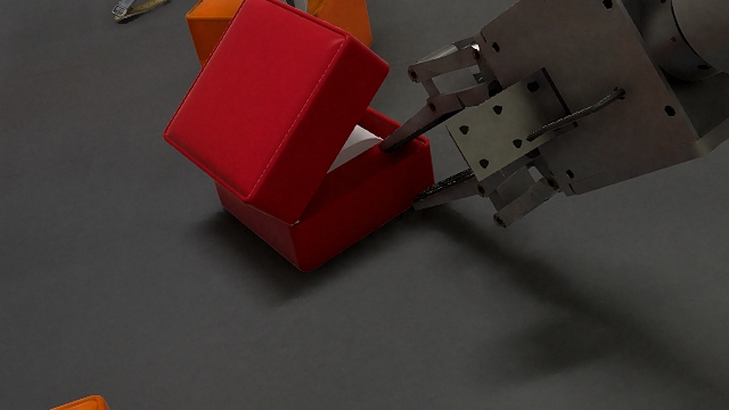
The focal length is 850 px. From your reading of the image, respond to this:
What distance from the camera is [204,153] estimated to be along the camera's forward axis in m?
0.46

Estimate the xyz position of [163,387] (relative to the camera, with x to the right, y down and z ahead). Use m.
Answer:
(-0.103, 0.094, 0.435)

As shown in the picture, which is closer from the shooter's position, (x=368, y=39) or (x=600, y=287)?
(x=600, y=287)

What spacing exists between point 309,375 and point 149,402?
82 millimetres

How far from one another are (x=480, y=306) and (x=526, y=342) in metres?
0.03

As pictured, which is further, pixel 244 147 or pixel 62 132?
pixel 62 132

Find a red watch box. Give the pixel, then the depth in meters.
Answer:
(277, 59), 0.450 meters

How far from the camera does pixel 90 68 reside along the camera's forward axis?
733mm

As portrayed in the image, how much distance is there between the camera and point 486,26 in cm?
34.9

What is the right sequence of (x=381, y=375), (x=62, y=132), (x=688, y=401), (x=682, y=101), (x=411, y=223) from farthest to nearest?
1. (x=62, y=132)
2. (x=411, y=223)
3. (x=381, y=375)
4. (x=688, y=401)
5. (x=682, y=101)

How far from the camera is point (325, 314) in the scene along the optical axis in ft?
1.50

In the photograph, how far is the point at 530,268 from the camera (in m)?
0.46

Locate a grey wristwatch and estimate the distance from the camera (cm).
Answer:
[122,13], 79.6 cm

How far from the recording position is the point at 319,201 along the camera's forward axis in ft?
1.56

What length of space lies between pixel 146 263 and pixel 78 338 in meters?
0.06

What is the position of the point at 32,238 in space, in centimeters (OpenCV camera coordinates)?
(-21.7, 2.2, 55.4)

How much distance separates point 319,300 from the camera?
0.47 metres

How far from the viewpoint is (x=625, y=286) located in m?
0.44

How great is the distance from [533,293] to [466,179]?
69 mm
